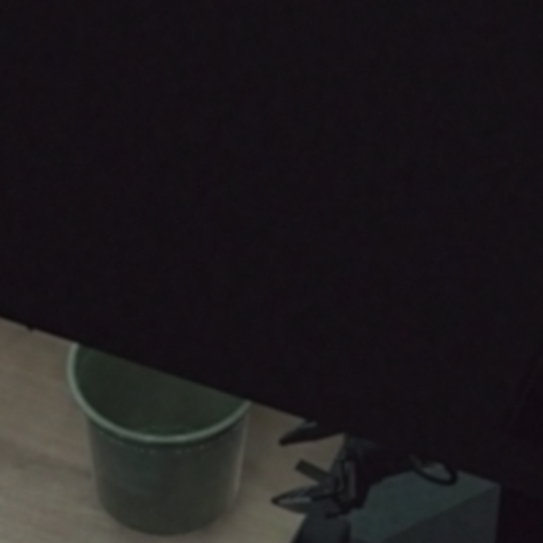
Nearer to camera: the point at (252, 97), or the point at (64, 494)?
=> the point at (252, 97)
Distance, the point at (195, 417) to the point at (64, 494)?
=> 0.18 meters
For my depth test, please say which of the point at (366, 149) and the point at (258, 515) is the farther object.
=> the point at (258, 515)
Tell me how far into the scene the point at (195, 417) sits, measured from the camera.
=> 3.38 meters
